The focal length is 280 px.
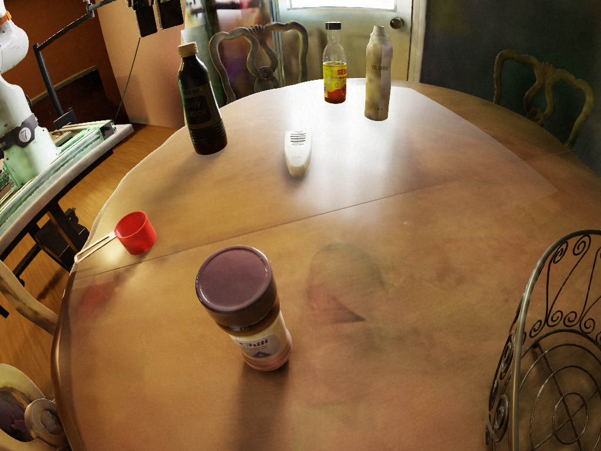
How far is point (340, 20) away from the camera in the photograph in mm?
1188

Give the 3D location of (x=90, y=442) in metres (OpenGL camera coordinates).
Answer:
(-0.206, -0.212, -0.158)

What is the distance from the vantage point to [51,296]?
44.89 inches

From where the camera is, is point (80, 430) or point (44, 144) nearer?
point (80, 430)

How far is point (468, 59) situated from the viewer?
100.1cm

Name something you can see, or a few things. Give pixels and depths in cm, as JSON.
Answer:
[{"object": "oil bottle", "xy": [337, 87], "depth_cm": 60.8}, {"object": "dark wire basket", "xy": [516, 343], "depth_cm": 11.3}, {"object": "dark sauce bottle", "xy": [205, 104], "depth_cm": 43.2}, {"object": "wooden chair", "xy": [261, 36], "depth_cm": 108.5}, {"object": "red measuring cup", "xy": [135, 236], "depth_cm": 31.0}, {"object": "spray bottle", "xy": [374, 107], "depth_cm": 53.9}]

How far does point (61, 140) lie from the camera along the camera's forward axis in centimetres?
62.6

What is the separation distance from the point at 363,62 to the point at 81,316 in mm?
1555

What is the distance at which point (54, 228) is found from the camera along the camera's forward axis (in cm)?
109.6

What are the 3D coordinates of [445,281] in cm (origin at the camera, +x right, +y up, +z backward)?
(16.0, -6.2, -27.5)

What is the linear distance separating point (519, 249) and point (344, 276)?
0.810 ft

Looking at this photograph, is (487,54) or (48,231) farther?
(48,231)

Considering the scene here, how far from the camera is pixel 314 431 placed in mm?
183

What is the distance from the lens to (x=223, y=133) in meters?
0.49

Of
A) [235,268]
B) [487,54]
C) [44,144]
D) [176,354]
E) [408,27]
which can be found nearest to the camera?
[235,268]

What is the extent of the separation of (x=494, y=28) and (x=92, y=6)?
1583 millimetres

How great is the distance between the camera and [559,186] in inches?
15.07

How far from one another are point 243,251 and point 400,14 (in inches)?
56.46
